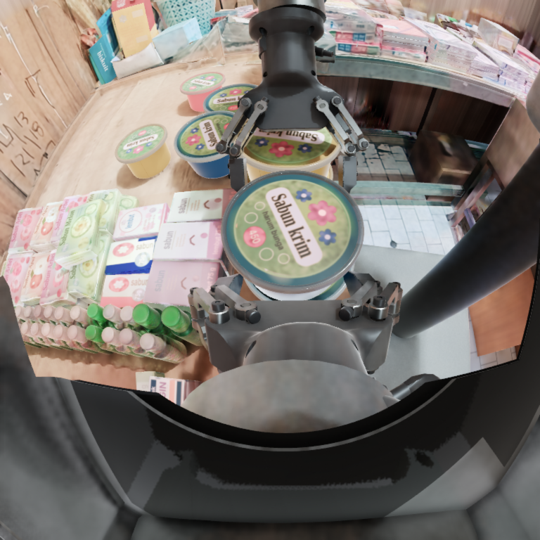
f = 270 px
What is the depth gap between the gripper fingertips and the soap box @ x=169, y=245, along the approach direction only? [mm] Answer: Roughly 43 mm
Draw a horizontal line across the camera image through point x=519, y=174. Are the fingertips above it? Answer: No
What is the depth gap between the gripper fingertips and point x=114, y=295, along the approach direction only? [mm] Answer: Roughly 25 mm
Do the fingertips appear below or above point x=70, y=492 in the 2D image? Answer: Above
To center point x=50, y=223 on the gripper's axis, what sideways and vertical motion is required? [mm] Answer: 385 mm to the left / 47 mm up
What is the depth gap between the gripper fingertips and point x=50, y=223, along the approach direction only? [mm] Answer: Roughly 97 mm
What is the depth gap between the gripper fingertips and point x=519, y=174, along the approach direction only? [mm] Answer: Roughly 73 mm
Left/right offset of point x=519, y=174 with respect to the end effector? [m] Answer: 0.335 m to the right
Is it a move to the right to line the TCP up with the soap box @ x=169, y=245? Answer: No
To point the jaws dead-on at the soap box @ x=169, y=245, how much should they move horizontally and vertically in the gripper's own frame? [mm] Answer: 133 mm to the left / 16 mm up
